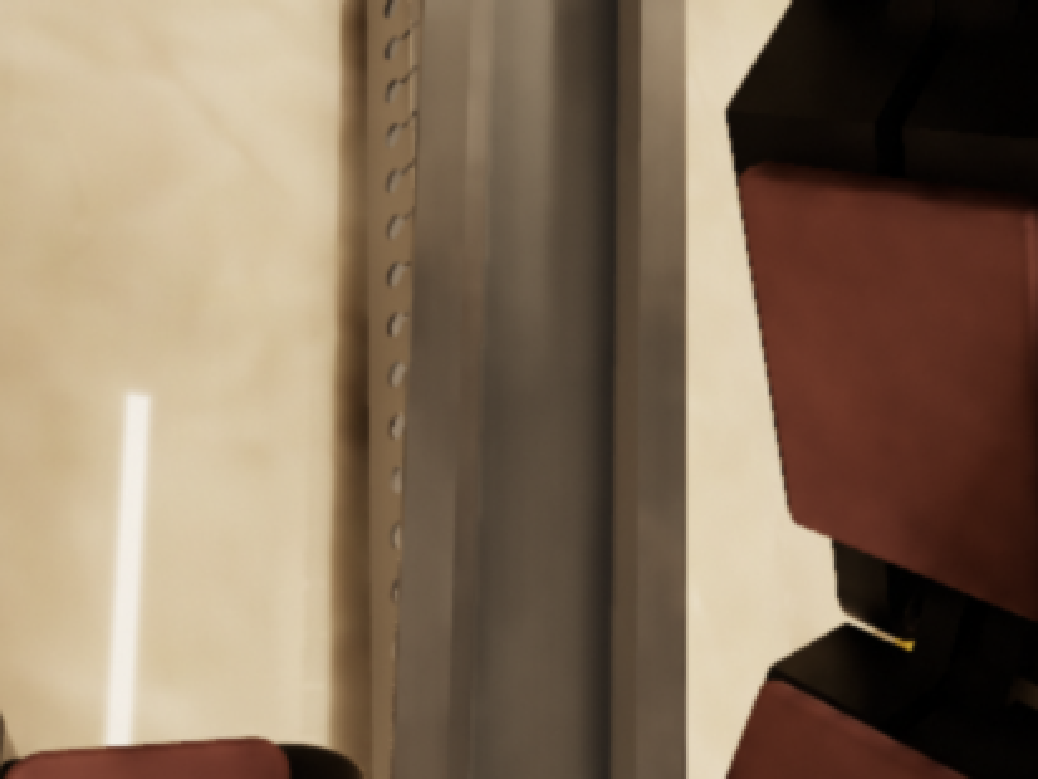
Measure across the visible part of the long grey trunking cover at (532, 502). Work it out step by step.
True size ≈ 2.3 cm
Opposite edges: (399, 502), (685, 502)
Size in the image = 685 − 399 = 286 px
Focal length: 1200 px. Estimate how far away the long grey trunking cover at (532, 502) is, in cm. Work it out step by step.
Depth = focal length × true size ÷ size in the image = 1200 × 2.3 ÷ 286 = 9.7 cm
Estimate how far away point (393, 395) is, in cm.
23.5
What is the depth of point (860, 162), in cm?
7.6
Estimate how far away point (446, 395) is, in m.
0.098
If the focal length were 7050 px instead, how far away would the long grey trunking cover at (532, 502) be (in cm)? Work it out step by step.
Depth = focal length × true size ÷ size in the image = 7050 × 2.3 ÷ 286 = 56.7 cm
